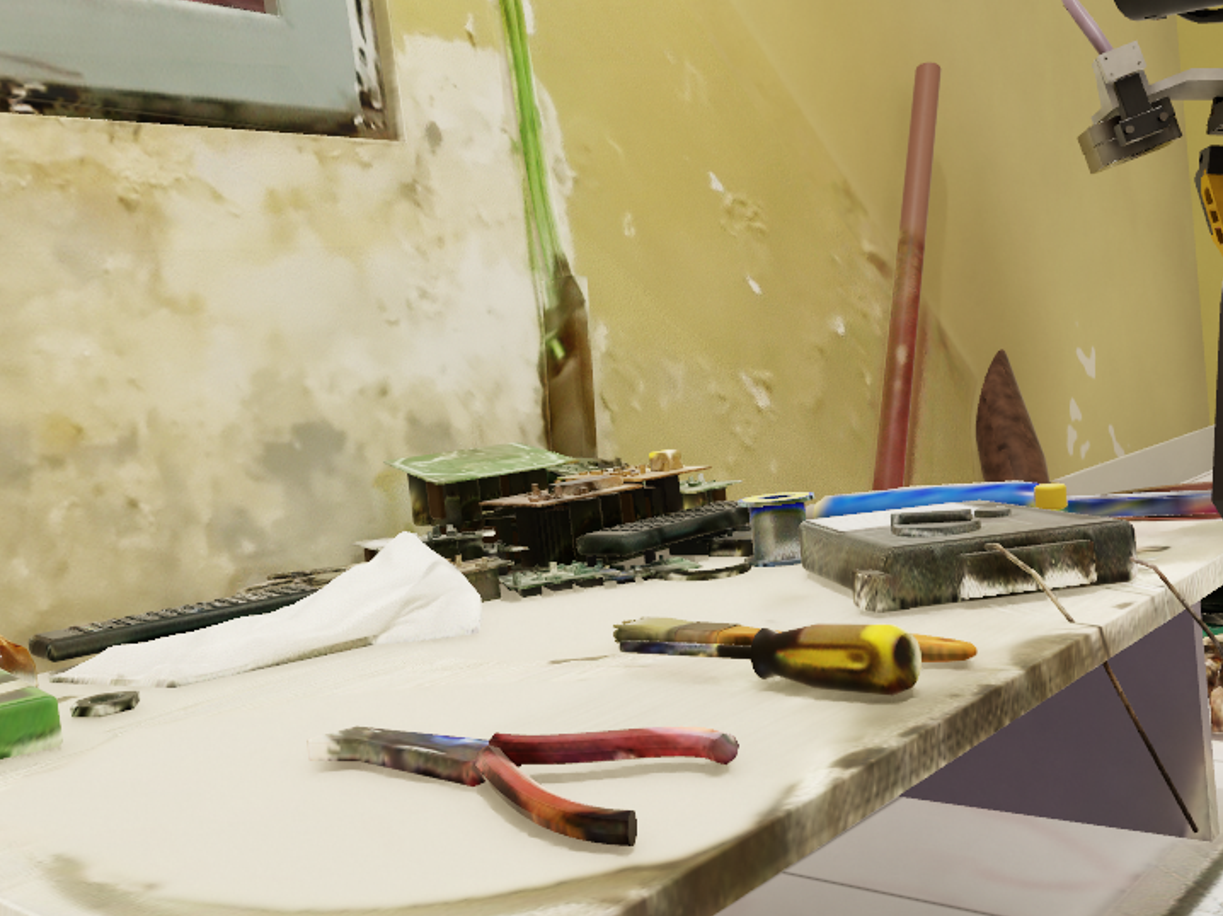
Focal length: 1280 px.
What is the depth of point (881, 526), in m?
0.735
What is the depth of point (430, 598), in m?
0.761
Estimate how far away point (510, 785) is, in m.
0.413
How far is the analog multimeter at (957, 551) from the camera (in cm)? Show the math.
True span ~ 18.2 cm
Opposite edges: (807, 570), (1134, 531)
Apparent span = sqrt((1134 - 807)**2 + (570 - 531)**2) = 329 px
Distance from the camera = focal length * true span / apparent span = 1280 * 18.2 / 329 = 70.8 cm
